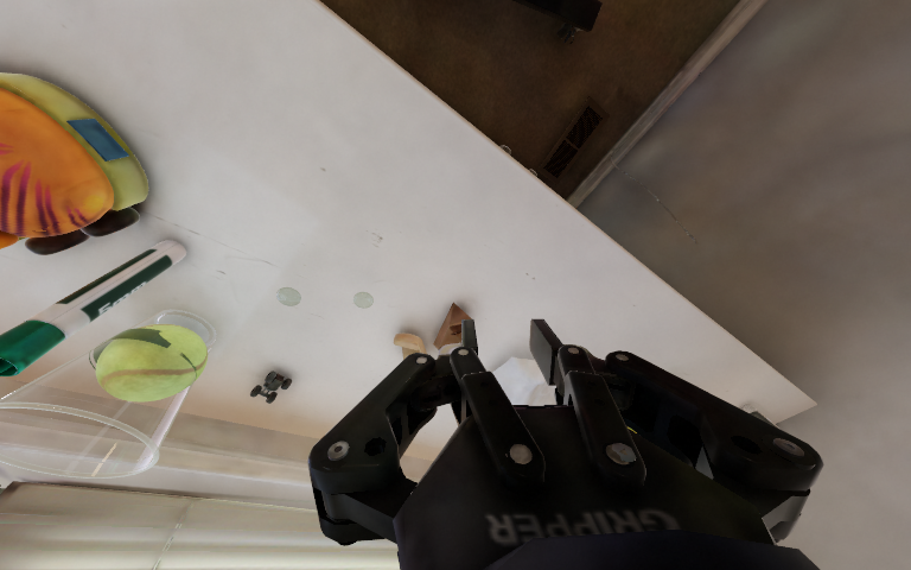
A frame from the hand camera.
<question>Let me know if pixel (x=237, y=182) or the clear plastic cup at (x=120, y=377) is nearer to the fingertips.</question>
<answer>pixel (x=237, y=182)</answer>
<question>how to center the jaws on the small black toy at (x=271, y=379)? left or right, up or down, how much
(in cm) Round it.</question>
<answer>left: 23 / down: 11</answer>
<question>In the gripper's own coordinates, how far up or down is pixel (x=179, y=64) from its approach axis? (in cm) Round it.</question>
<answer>up: 16</answer>
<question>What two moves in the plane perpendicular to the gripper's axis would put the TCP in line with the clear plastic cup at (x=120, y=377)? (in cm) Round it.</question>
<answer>left: 26 / down: 4</answer>
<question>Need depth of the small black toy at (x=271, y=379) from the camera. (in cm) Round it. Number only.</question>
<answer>30</answer>
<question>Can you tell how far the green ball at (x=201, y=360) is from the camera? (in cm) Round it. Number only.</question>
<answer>24</answer>
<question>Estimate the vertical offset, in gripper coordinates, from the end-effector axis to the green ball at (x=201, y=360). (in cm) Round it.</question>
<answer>down: 6</answer>
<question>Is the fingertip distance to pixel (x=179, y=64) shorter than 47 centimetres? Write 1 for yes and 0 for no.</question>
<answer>1</answer>
